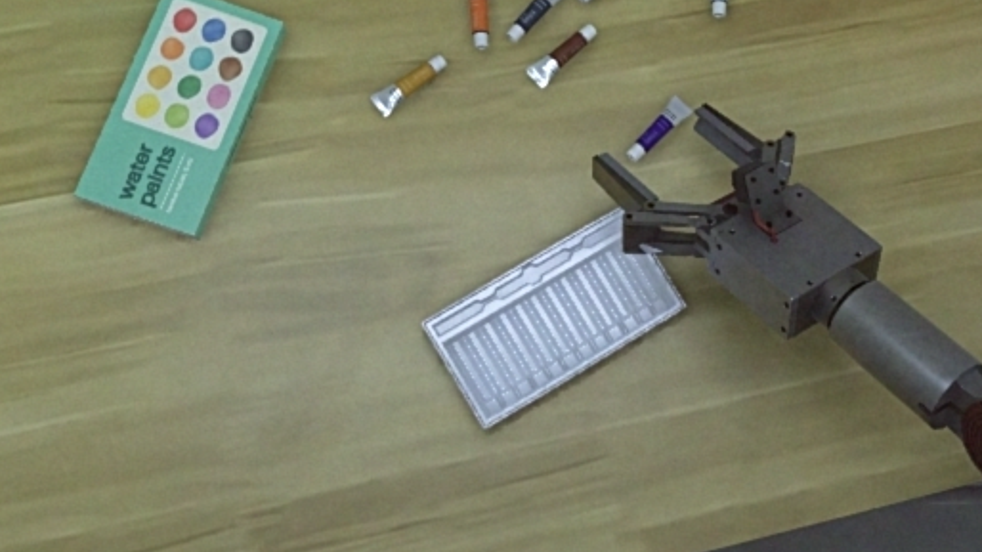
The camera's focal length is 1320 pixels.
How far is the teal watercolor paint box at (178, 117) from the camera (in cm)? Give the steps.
Real size: about 18.1 cm
Edge pixels: (136, 219), (227, 2)
Size in pixels = sqrt((227 - 136)^2 + (219 - 2)^2) = 235 px
Distance = focal length * real size / size in pixels = 1320 * 18.1 / 235 = 101.7 cm
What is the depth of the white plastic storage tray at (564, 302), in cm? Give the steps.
Real size: about 9.3 cm
Edge pixels: (523, 263), (585, 368)
Size in pixels = sqrt((585 - 523)^2 + (368 - 263)^2) = 122 px
Distance = focal length * real size / size in pixels = 1320 * 9.3 / 122 = 100.6 cm
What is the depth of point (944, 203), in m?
1.08
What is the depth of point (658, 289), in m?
1.03
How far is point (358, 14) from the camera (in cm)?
105.1
